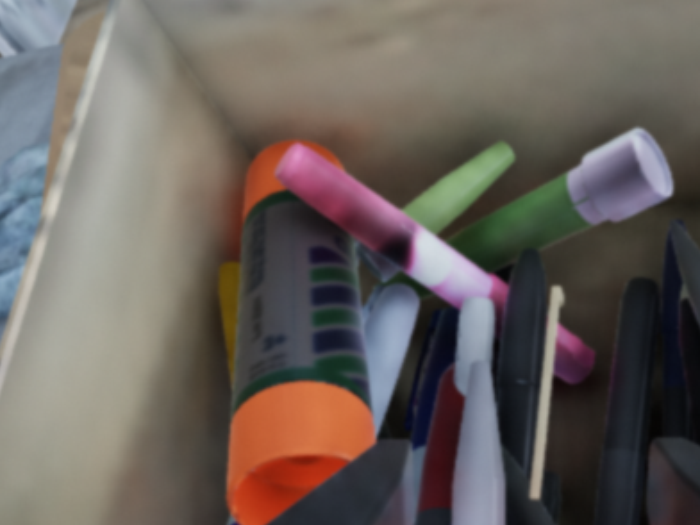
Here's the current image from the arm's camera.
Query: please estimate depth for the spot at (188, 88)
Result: 204 millimetres
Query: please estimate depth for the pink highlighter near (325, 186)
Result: 177 millimetres
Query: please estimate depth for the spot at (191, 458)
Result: 180 millimetres
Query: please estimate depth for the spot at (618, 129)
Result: 208 millimetres
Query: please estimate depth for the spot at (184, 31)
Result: 196 millimetres
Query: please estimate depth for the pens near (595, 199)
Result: 182 millimetres
